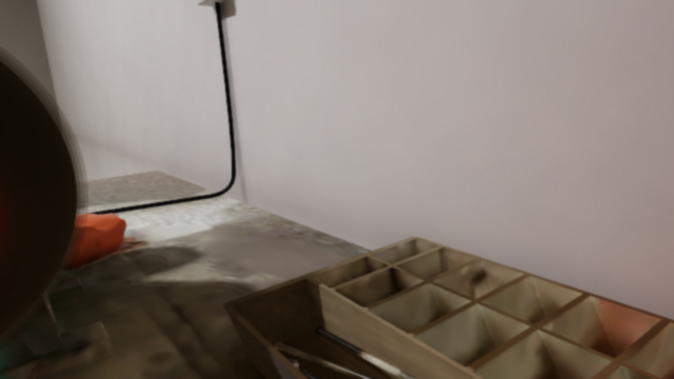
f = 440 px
- Which is the closer of the two, the surface at (304, 40) or the surface at (491, 234)?
- The closer one is the surface at (491, 234).
- What depth would a depth sensor at the camera report for the surface at (425, 0), in mm?
- The camera is 431 mm from the surface at (425, 0).
- How far does the surface at (304, 40) sit from the surface at (292, 296), in mm?
- About 390 mm apart.
- What's the depth to the surface at (292, 296), in mm?
- I'd estimate 340 mm.
- checking depth order, the surface at (534, 264) or the surface at (613, 219) nearer the camera?
- The nearer one is the surface at (613, 219).
